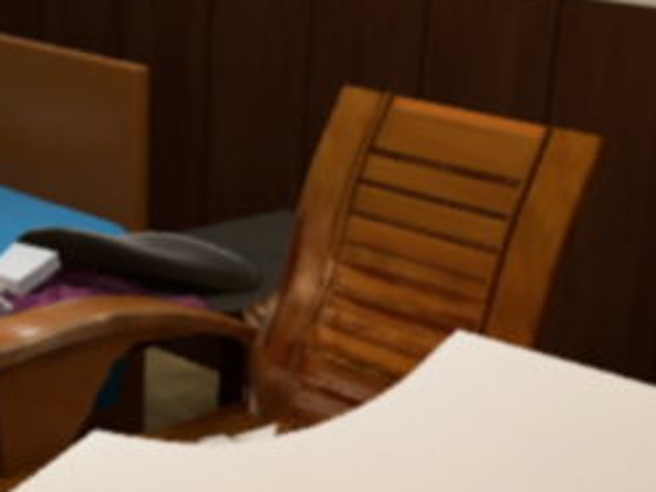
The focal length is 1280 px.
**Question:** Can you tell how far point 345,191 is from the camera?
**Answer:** About 2.10 meters

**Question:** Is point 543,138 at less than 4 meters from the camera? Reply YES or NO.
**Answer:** YES

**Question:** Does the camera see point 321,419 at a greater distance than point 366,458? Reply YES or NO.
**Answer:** YES

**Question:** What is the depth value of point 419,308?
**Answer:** About 1.98 meters

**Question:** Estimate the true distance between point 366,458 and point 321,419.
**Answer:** About 0.71 meters

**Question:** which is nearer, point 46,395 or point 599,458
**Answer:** Point 599,458

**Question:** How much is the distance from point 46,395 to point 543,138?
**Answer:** About 0.82 meters

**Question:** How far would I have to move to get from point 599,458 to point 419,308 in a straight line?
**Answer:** About 0.64 meters

